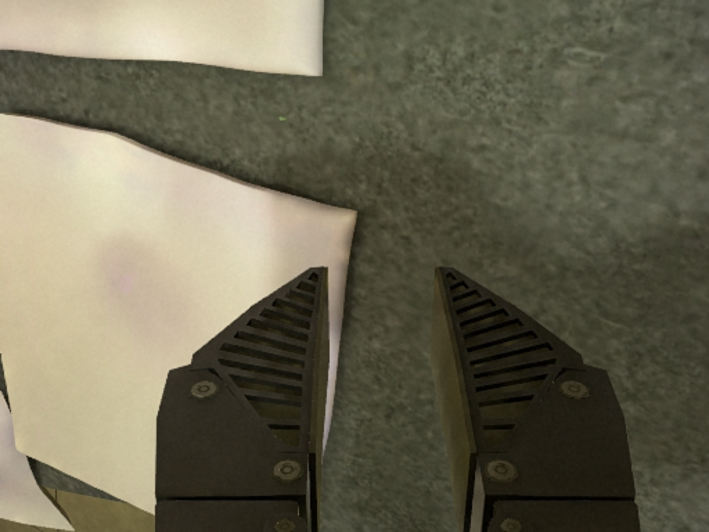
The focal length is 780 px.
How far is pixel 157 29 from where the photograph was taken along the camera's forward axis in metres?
0.37

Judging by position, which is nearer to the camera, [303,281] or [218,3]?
[303,281]

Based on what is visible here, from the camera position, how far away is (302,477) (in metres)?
0.13

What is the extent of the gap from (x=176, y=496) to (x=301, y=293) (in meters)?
0.06

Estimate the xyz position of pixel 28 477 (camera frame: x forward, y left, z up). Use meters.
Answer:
(0.589, 0.246, -0.159)

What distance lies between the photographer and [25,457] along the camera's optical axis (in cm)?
58.0

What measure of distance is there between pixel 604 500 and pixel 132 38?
0.33 m

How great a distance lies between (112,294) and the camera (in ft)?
1.50

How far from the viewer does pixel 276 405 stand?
145 millimetres

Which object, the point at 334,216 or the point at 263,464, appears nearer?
the point at 263,464

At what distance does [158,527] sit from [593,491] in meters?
0.07

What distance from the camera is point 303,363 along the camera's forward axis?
155 mm

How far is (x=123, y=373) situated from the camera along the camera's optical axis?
1.565 feet

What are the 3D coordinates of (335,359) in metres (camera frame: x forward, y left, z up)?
(0.413, 0.010, -0.050)

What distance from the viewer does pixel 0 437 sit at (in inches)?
22.56

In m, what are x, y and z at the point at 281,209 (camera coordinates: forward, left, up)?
(0.384, 0.036, 0.028)

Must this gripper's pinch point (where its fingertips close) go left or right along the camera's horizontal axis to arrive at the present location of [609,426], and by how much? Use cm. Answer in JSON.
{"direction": "right", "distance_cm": 3.9}

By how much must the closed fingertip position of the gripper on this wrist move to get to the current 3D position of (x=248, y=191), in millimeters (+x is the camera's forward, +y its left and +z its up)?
(195, 59, 49)

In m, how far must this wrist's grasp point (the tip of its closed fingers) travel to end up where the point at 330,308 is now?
0.20

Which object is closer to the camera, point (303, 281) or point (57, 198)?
point (303, 281)

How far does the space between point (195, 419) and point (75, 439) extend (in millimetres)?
424

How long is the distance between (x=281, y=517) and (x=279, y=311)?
60mm

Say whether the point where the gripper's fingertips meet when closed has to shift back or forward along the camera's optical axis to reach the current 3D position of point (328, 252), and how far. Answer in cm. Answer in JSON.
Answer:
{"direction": "forward", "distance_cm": 18.8}

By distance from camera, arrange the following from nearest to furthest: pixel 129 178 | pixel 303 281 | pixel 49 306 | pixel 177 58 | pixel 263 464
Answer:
pixel 263 464 → pixel 303 281 → pixel 177 58 → pixel 129 178 → pixel 49 306

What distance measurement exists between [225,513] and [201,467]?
0.45 inches

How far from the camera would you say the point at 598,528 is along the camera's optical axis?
0.12 meters

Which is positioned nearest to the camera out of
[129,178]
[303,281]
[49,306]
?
[303,281]
